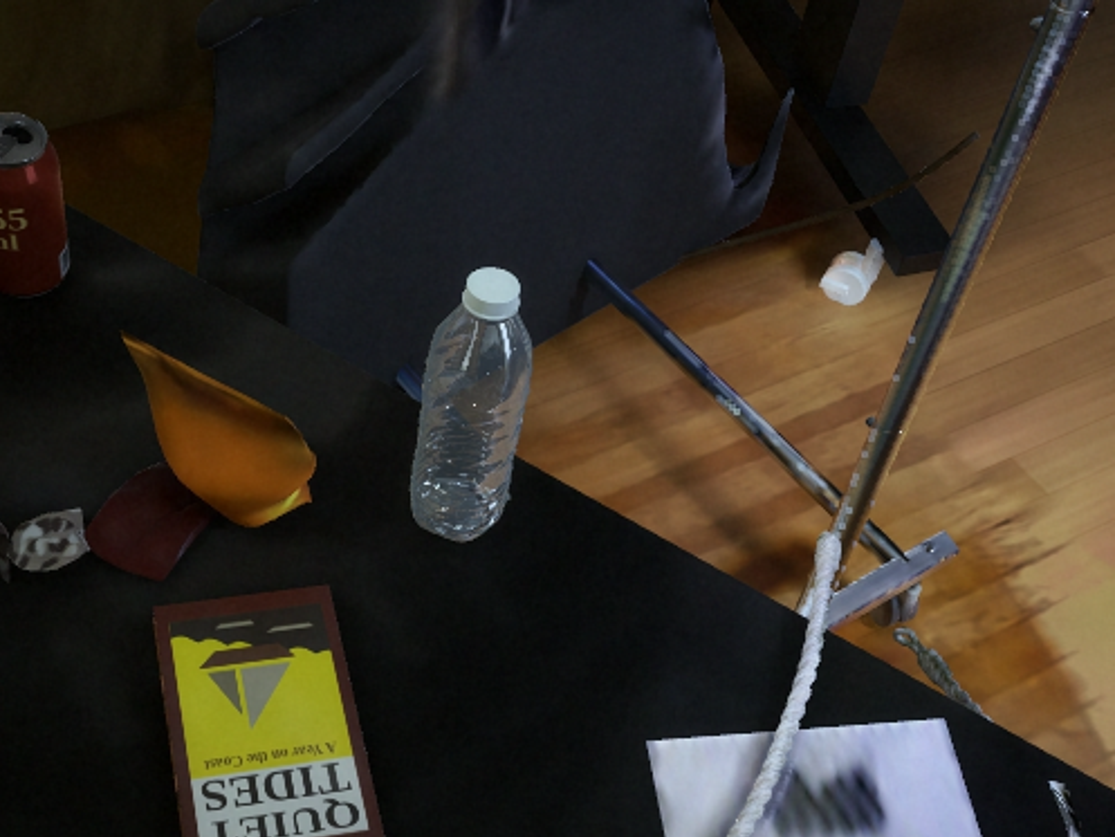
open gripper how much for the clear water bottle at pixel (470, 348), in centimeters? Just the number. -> 6.2
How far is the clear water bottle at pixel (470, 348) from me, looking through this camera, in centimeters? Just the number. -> 91.7
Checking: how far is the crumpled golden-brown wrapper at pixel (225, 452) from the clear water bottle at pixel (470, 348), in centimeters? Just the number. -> 16.8
